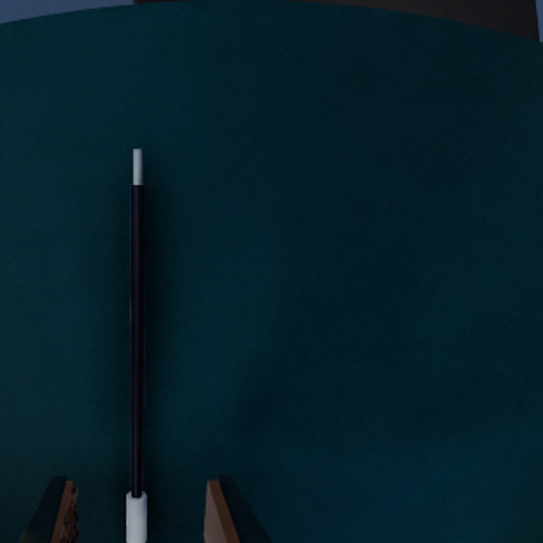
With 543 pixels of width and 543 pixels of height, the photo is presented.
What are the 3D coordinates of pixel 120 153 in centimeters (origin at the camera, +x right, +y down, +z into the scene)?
(-4.1, -3.5, 13.9)

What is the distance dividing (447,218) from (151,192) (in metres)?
0.099

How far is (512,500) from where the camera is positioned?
22.6cm

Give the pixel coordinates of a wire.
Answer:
(137,279)

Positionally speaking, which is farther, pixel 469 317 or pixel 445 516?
pixel 445 516

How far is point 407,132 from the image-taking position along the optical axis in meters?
0.160

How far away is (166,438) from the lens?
167 mm

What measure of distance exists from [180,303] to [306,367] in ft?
0.162

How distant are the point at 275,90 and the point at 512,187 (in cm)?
9.4

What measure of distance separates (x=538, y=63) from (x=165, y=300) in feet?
0.534

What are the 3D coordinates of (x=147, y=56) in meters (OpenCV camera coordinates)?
(-0.031, -0.062, 0.135)

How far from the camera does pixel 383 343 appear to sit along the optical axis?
0.178m

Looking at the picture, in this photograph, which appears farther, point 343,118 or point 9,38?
point 343,118

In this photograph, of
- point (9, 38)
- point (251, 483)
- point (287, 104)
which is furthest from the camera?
point (251, 483)

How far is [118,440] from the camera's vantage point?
0.162 metres

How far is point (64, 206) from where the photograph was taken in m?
0.139

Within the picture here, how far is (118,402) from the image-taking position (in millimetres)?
159

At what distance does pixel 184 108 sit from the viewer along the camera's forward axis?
0.141 meters
